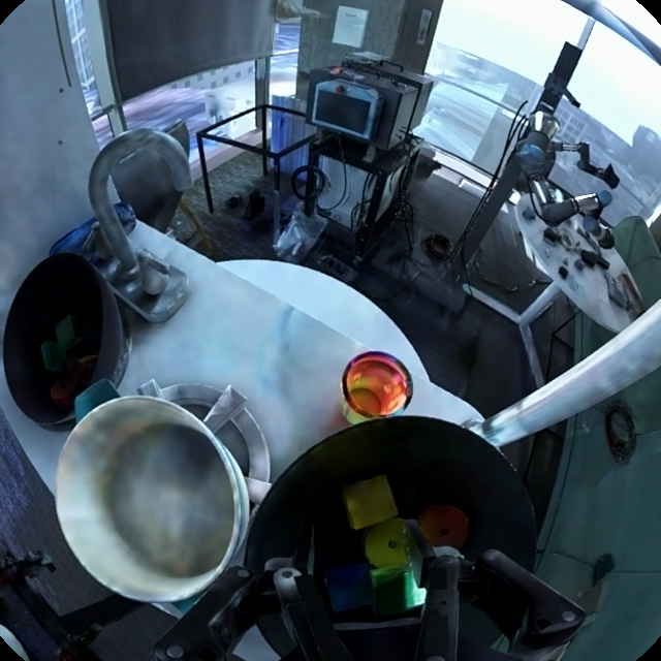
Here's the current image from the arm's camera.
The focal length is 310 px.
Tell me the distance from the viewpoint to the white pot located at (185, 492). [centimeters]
18.3
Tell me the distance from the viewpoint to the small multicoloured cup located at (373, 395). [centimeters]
26.6
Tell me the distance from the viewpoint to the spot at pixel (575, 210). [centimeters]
81.6
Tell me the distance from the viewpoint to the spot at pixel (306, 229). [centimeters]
179.3
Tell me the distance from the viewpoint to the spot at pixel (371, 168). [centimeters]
130.5
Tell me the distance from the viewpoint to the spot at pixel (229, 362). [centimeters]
26.9
